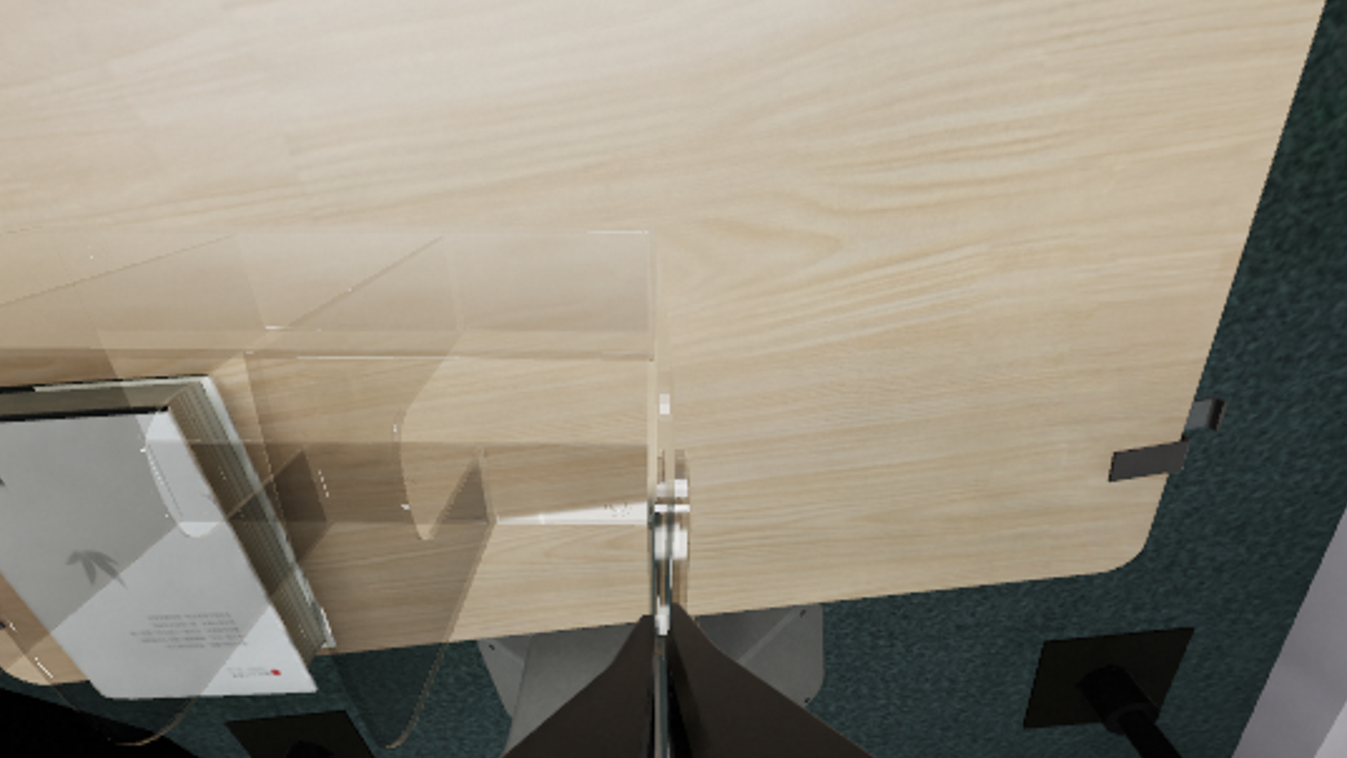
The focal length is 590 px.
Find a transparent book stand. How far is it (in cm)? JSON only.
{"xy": [18, 528], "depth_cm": 14.3}
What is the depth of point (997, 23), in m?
0.24
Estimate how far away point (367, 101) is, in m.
0.25
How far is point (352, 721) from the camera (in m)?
1.49
